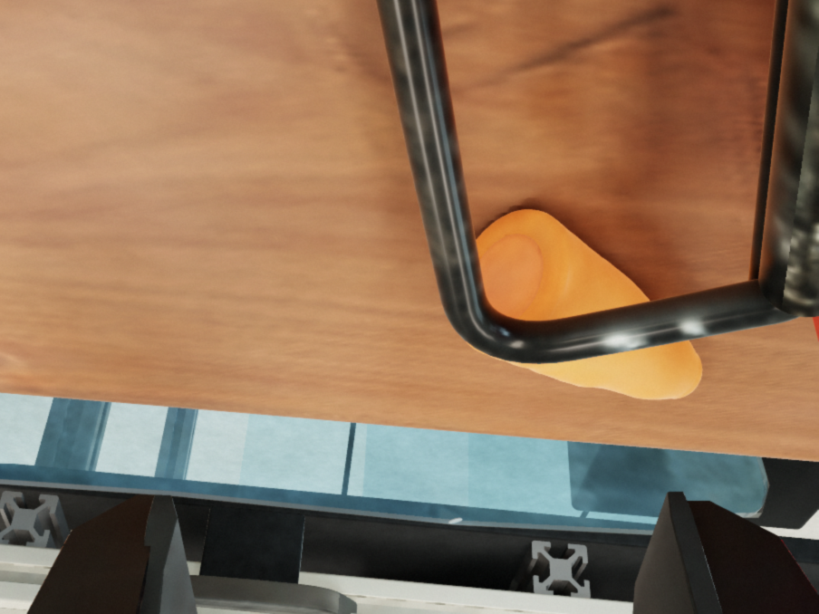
Prompt: Does point (196,21) lie on the left-hand or right-hand side of the gripper?
Response: left

Prompt: Distance the end effector must still advance to draw level with point (196,21)? Answer in cm.
Response: approx. 9.5 centimeters

